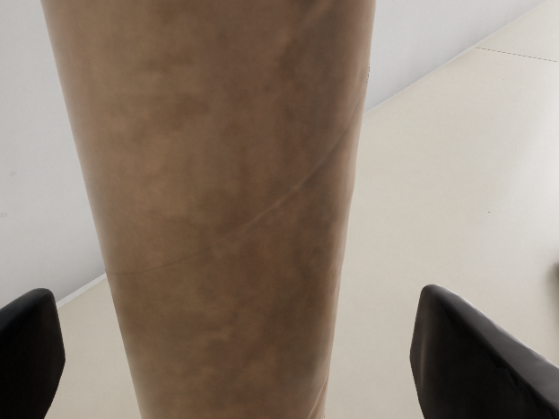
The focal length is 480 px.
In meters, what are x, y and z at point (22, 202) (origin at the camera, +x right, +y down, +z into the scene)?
(-0.139, -0.004, 0.257)

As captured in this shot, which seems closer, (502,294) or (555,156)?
(502,294)

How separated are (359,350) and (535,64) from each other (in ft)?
2.085

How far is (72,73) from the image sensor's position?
0.063 meters

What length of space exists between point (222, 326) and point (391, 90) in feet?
1.861

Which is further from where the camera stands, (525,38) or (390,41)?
(525,38)

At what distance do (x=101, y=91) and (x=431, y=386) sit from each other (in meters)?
0.082

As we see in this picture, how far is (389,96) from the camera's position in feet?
1.983

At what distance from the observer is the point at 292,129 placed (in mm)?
64

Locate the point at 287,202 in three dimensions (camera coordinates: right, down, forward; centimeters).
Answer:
(0.1, -0.1, 7.0)

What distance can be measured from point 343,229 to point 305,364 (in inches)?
1.17

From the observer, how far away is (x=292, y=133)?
0.210 ft

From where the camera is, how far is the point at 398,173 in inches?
17.71

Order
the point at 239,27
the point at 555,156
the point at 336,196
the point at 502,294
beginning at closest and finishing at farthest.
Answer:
the point at 239,27 → the point at 336,196 → the point at 502,294 → the point at 555,156

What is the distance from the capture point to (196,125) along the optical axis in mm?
60

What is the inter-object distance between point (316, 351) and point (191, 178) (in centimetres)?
5.0

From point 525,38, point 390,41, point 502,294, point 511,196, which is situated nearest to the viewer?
point 502,294

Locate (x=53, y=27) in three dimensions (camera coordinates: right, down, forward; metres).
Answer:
(-0.029, -0.024, 0.062)

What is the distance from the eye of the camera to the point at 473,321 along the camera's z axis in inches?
3.53

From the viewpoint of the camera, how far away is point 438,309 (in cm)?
9.6

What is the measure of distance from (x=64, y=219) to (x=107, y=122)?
0.799 ft

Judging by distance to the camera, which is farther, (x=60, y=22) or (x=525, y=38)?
(x=525, y=38)

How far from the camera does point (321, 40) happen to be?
0.059m
